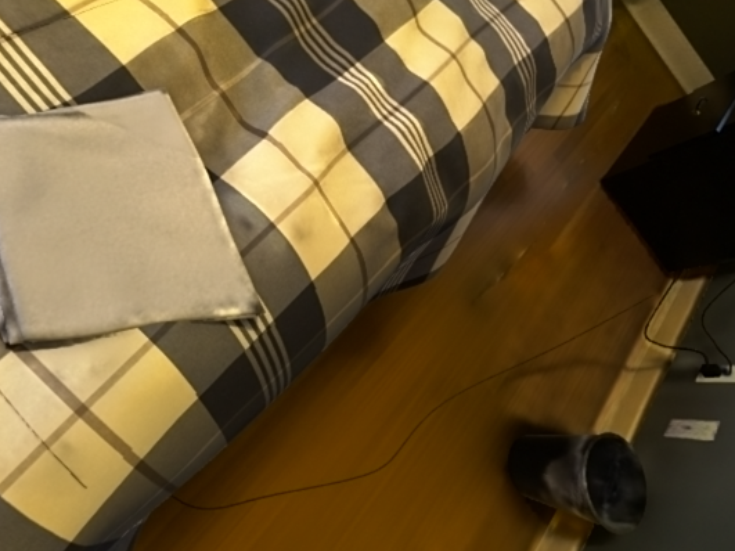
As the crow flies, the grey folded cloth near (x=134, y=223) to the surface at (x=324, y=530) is 98.8 cm.
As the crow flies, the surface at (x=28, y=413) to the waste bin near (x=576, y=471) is 128.8 cm.
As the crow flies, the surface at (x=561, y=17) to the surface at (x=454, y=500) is 114.1 cm.
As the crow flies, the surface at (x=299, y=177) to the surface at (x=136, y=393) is 26.1 cm.
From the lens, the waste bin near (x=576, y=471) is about 129.9 cm away.
